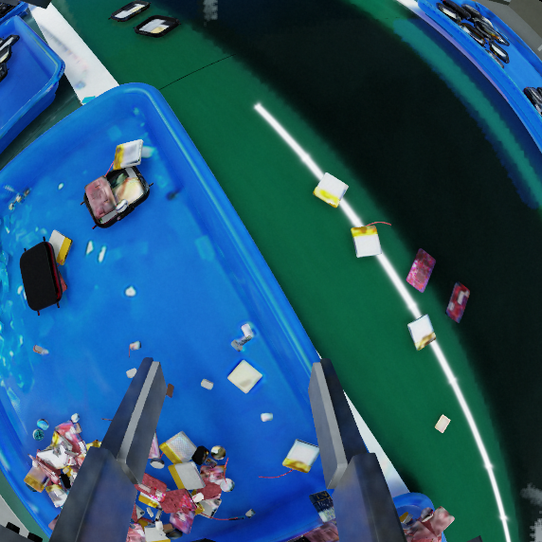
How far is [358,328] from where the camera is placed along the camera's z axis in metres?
0.179

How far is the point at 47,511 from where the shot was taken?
0.116 metres

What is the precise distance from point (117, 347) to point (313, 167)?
0.178m

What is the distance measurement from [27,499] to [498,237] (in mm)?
450

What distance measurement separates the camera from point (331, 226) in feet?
0.619

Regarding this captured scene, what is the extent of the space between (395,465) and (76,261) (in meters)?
0.270

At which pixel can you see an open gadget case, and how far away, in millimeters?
(105, 210), 161 millimeters

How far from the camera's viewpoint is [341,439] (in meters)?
0.076

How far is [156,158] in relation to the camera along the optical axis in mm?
176

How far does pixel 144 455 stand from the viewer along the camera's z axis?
0.077m

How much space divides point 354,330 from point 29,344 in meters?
0.228

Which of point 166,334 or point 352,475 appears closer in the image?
point 352,475

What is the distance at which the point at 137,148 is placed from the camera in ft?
0.525

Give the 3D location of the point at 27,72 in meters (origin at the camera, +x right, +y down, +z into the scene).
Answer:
(-0.265, -0.240, 0.188)

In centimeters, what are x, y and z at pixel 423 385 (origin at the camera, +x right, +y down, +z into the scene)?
(11.1, 7.9, 17.6)

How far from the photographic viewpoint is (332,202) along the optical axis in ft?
0.614

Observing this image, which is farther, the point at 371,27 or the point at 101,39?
the point at 371,27

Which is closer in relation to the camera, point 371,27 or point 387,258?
point 387,258
